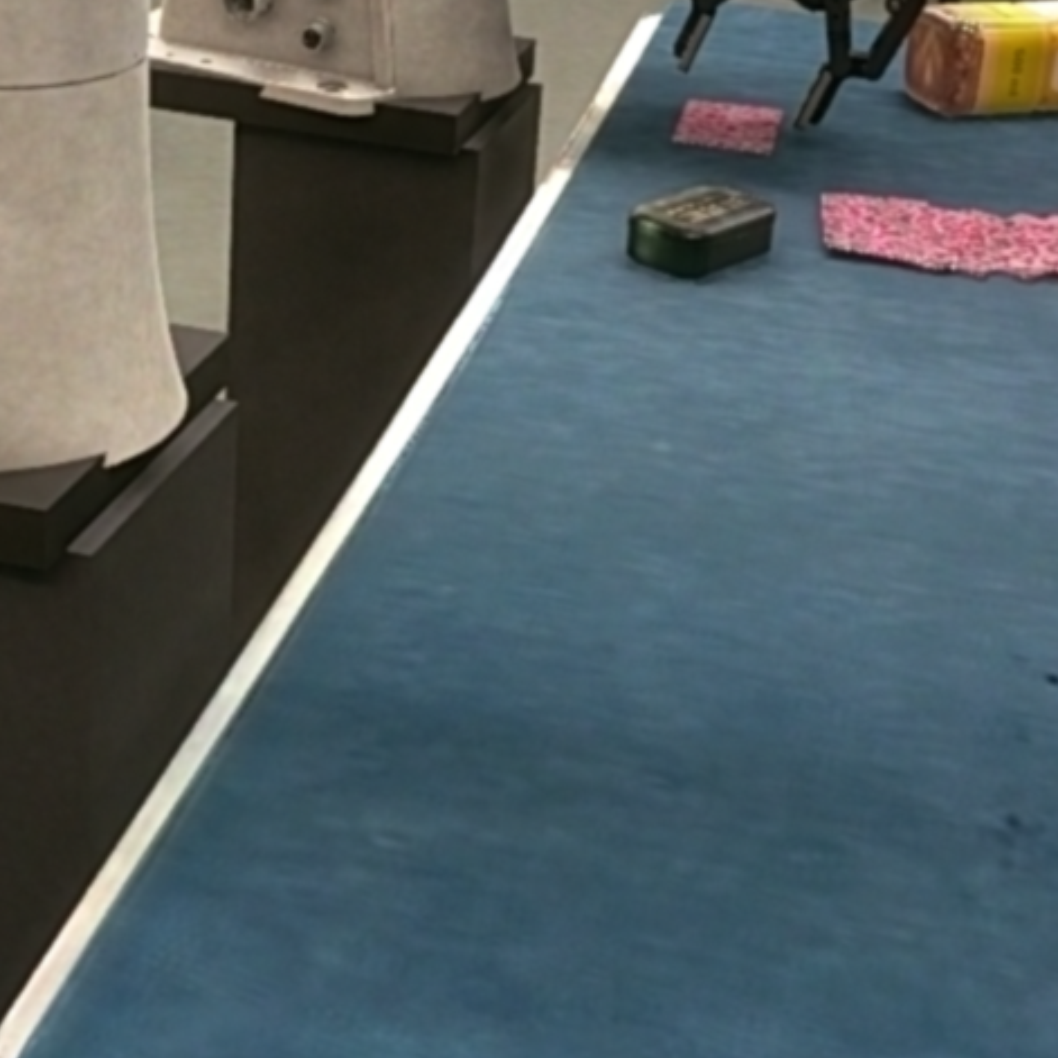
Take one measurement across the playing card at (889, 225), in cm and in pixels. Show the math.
Physical span ≈ 5.6 cm
Opposite edges: (822, 219), (932, 229)
Apparent span = √((932 − 822)² + (229 − 219)²) = 110 px
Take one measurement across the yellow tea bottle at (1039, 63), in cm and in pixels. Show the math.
Physical span ≈ 6.7 cm
Opposite edges: (1037, 2), (1042, 109)
Apparent span = √((1042 − 1037)² + (109 − 2)²) = 107 px
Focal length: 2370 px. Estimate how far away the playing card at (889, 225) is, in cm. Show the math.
Distance from the camera = focal length × physical span / apparent span = 2370 × 5.6 / 110 = 120.7 cm
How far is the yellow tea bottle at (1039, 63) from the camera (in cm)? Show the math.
Distance from the camera = focal length × physical span / apparent span = 2370 × 6.7 / 107 = 148.4 cm
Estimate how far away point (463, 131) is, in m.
1.287
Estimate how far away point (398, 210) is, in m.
1.308
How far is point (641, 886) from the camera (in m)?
0.673
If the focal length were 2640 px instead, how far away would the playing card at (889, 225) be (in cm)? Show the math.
Distance from the camera = focal length × physical span / apparent span = 2640 × 5.6 / 110 = 134.4 cm
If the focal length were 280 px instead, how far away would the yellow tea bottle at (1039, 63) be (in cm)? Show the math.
Distance from the camera = focal length × physical span / apparent span = 280 × 6.7 / 107 = 17.5 cm
